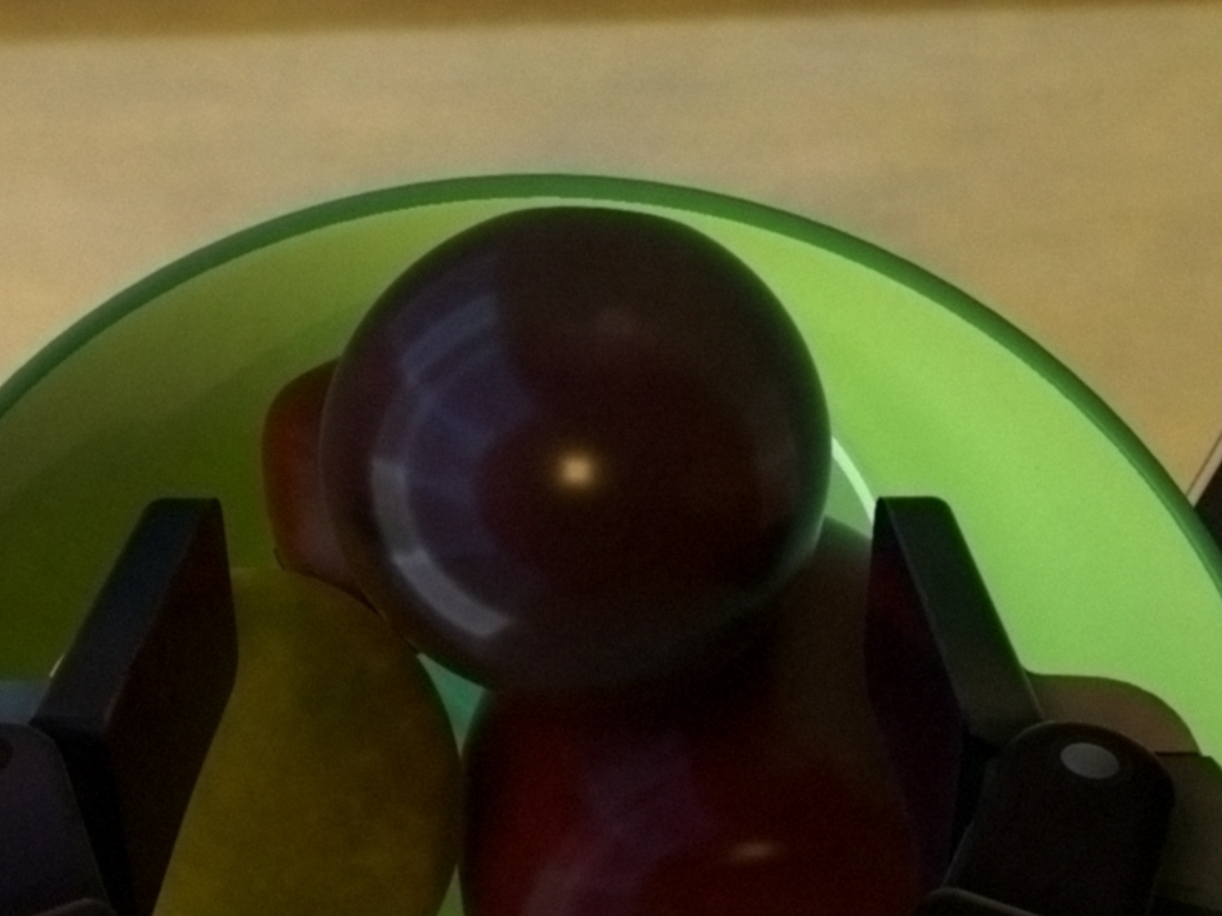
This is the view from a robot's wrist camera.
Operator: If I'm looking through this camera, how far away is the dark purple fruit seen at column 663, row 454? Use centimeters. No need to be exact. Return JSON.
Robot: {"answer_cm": 14}
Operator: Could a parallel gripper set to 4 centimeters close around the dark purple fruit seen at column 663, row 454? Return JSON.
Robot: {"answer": false}
